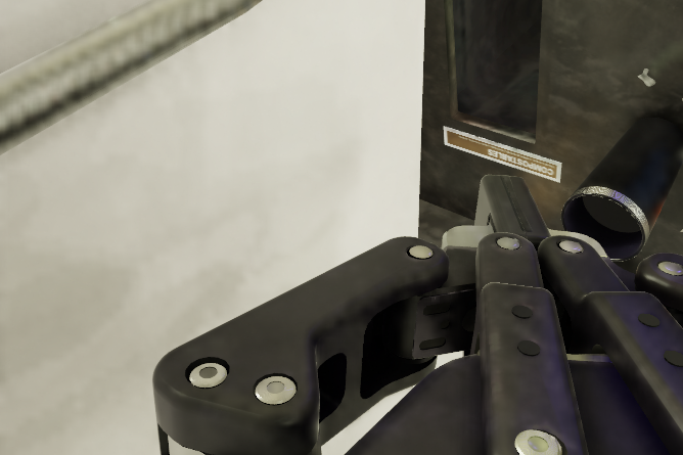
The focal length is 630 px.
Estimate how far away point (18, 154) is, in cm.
11.2
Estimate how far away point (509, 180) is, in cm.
16.2
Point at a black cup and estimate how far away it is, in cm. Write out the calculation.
Pixel: (646, 147)
Endpoints: (598, 163), (663, 205)
Span in pixels = √((663 − 598)² + (205 − 163)²) = 77 px
True span ≈ 7.6 cm
Distance = focal length × true span / span in pixels = 630 × 7.6 / 77 = 62.2 cm
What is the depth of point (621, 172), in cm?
62.8
